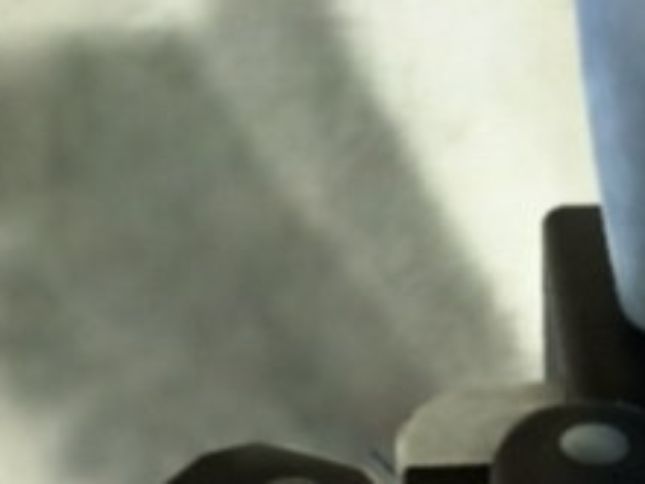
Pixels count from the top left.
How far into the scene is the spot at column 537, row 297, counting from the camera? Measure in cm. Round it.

about 34 cm

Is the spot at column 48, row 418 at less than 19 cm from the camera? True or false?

false

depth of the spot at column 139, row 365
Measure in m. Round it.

about 0.33 m

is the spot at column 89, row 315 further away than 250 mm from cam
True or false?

true

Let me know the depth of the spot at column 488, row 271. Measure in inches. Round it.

about 13 in

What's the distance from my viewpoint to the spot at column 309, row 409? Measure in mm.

about 345 mm

